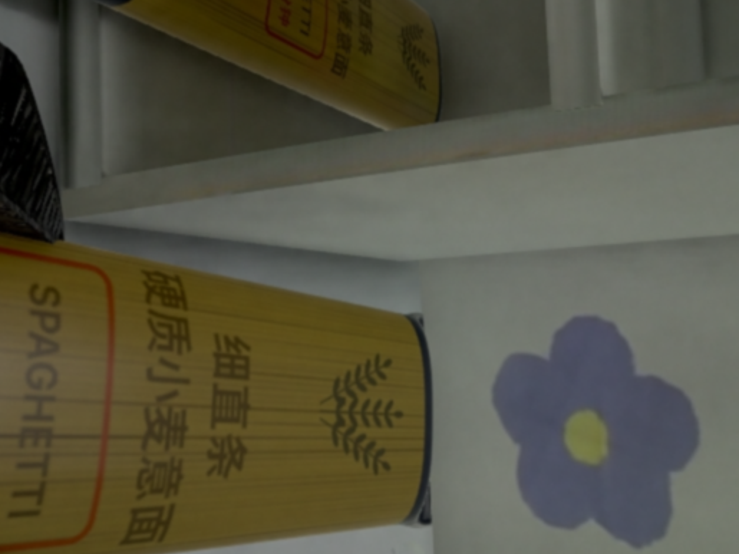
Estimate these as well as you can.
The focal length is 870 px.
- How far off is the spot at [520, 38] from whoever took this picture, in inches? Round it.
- 19 inches.
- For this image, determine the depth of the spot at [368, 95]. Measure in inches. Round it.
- 16 inches.
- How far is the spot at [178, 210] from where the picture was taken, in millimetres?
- 280 millimetres.
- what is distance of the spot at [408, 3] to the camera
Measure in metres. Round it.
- 0.44 metres.
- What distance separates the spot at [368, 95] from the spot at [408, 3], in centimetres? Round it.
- 7 centimetres.
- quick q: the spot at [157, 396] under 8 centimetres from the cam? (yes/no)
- No.
